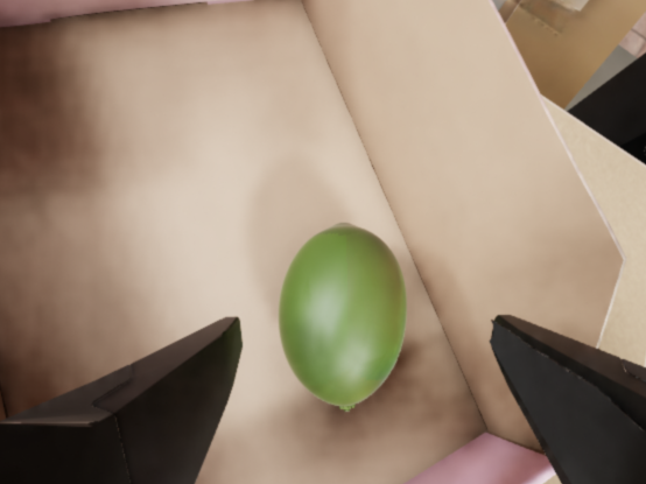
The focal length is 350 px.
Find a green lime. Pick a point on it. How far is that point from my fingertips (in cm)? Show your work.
Where the fingertips would meet: at (367, 335), depth ≈ 10.8 cm
Green lime: at (339, 315), depth ≈ 13.2 cm
Forward = object depth − fingertip depth = 13.2 − 10.8 = 2.4 cm
Right of the fingertips ≈ -0.9 cm
Down from the fingertips ≈ -0.1 cm
Straight-line distance = √(forward² + right² + down²) = √(2.4² + (-0.9)² + (-0.1)²) = 2.6 cm
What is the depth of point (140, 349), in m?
0.164
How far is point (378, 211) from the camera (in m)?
0.212
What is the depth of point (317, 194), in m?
0.205
